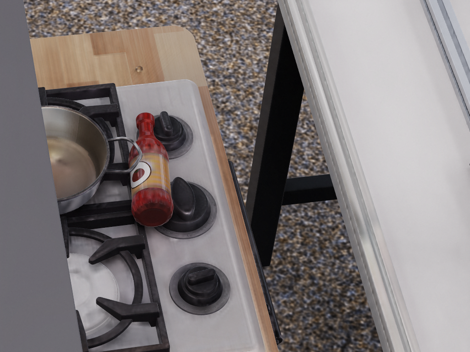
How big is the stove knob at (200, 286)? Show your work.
Physical size: about 3.5 cm
Endpoints: (180, 296), (219, 277)
Size in pixels = sqrt((219 - 180)^2 + (296 - 277)^2) = 43 px
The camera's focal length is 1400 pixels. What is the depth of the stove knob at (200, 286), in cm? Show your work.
Depth = focal length * physical size / size in pixels = 1400 * 3.5 / 43 = 114.0 cm
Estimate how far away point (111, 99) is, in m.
1.22
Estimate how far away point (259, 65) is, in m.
2.01
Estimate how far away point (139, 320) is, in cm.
108.9
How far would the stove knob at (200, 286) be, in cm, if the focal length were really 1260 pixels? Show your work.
Depth = focal length * physical size / size in pixels = 1260 * 3.5 / 43 = 102.6 cm
